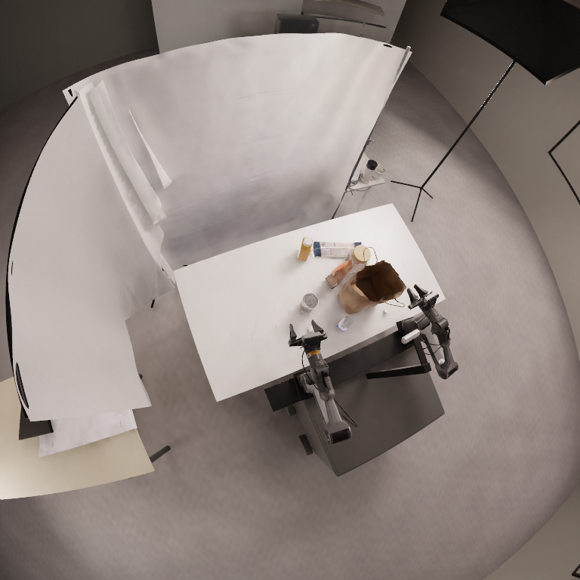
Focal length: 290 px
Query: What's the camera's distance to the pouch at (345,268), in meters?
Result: 1.39
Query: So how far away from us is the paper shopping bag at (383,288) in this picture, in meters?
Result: 1.42
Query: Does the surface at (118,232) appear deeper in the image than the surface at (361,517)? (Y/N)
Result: N.
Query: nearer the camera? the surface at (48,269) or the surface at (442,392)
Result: surface at (48,269)
